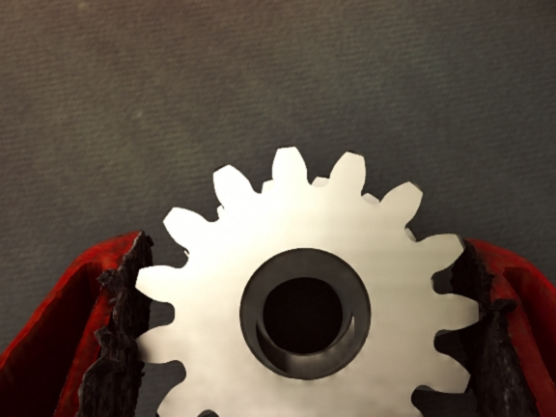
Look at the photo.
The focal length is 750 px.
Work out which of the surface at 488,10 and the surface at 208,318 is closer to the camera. The surface at 208,318.
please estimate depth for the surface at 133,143 15 cm.
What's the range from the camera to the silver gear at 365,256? 9 cm.
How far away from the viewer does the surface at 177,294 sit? 9 cm.
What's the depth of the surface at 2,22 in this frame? 16 cm.
